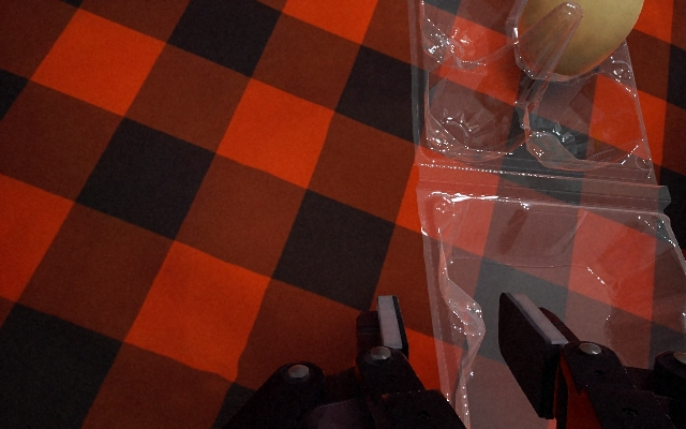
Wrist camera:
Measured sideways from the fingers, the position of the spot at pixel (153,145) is 0.112 metres to the left.
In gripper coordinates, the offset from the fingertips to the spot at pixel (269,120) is 0.067 metres to the left, 0.063 metres up and 0.068 metres forward.
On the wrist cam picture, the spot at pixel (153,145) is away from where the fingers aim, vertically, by 0.054 metres up.
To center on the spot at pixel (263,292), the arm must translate left.
